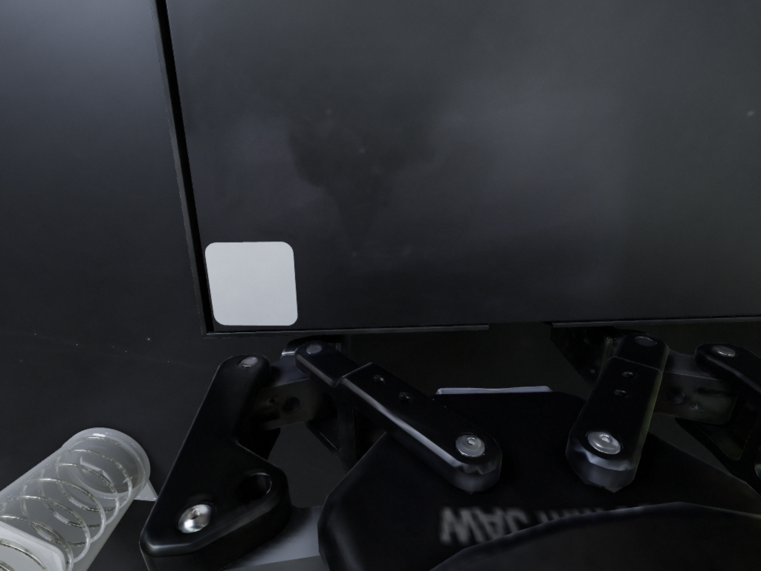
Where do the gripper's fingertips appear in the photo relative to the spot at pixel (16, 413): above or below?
Above
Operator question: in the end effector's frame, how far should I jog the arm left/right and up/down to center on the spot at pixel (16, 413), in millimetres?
231 millimetres left and 72 millimetres down
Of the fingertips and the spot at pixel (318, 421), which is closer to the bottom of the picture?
The spot at pixel (318, 421)
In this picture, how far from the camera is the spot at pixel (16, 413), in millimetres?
212 millimetres
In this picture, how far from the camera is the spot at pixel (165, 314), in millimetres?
197 millimetres
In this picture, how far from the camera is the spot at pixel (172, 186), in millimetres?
181 millimetres
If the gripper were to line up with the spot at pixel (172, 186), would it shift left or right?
Left
